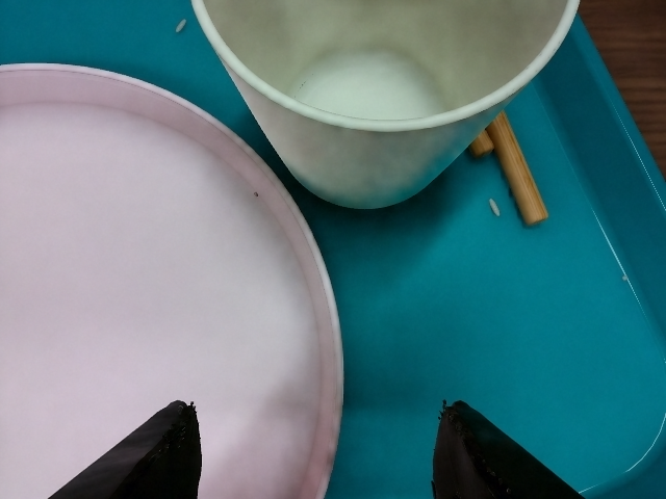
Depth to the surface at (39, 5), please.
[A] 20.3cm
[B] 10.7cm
[A] 20.3cm
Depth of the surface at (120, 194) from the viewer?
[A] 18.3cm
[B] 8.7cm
[A] 18.3cm
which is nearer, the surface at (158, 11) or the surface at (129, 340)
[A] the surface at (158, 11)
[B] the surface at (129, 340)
[B] the surface at (129, 340)
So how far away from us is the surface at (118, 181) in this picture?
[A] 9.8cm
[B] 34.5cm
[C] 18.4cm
[C] 18.4cm
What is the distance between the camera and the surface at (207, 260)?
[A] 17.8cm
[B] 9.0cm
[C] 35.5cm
[A] 17.8cm
